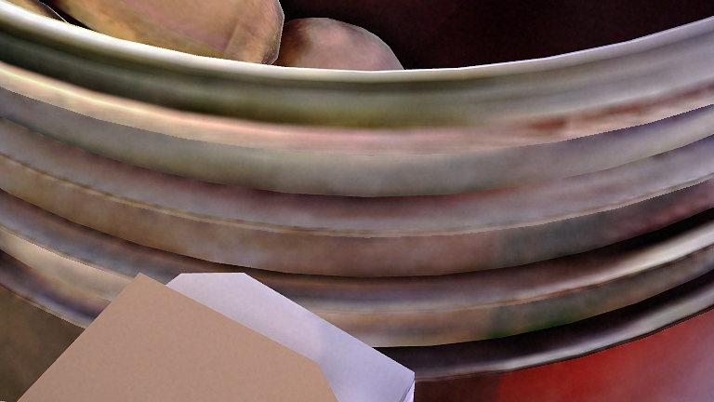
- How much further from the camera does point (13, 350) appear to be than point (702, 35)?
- That's about 14 cm.
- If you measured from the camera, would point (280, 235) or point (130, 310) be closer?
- Point (130, 310), it seems.
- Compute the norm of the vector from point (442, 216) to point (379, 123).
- That's roughly 4 cm.
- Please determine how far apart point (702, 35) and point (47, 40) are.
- My estimate is 10 cm.
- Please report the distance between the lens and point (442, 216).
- That's 35 cm.
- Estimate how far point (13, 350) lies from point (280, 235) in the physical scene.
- Close to 12 cm.
